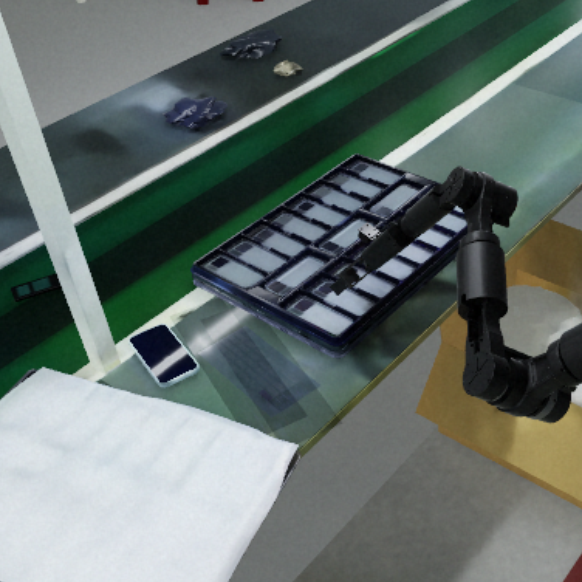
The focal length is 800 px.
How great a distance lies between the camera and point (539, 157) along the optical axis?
1992 millimetres

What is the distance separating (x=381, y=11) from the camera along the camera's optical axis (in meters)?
2.811

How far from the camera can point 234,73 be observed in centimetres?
251.3

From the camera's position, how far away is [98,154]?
219.1 cm

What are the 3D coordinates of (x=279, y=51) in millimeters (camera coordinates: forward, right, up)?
(2613, -32, 750)

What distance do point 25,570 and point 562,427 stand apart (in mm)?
1252

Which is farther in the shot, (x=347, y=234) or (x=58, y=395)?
(x=347, y=234)

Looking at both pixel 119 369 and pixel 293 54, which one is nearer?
pixel 119 369

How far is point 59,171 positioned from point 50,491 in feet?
3.482

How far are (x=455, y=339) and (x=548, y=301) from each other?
10.50 inches

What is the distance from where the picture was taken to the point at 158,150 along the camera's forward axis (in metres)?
2.177

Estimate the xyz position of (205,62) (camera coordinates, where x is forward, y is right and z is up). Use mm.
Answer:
(2590, -261, 704)

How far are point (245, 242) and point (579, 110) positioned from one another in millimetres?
1042

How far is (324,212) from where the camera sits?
5.967ft

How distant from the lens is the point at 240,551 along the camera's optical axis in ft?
3.843

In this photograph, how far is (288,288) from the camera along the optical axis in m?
1.618

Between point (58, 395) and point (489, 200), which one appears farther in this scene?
point (58, 395)

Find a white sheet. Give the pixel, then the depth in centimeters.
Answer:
[180, 520], 122.7 centimeters
